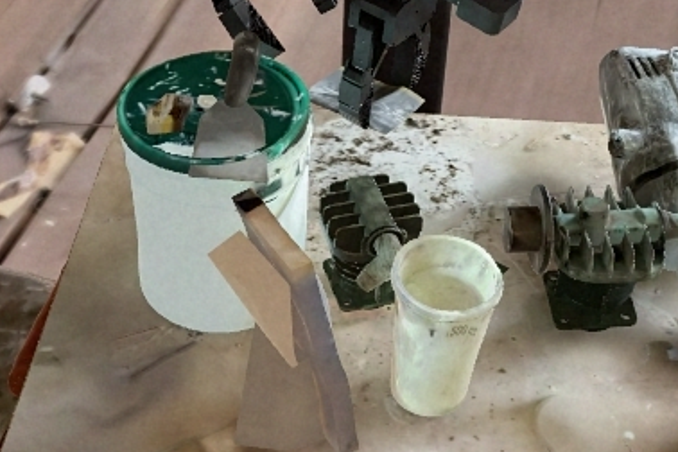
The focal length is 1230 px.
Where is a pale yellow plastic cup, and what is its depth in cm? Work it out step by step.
Location: (445, 302)
Edges: (394, 325), (487, 325)
Size in the image = 487 - 394 = 93 px
True size ≈ 8.3 cm
Distance from the camera = focal length * true size / size in the image = 1230 * 8.3 / 93 = 109.8 cm
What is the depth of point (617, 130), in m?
1.284
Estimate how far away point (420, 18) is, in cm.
124.7
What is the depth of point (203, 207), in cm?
114.7
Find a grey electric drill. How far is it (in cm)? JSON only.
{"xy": [651, 126], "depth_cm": 127.6}
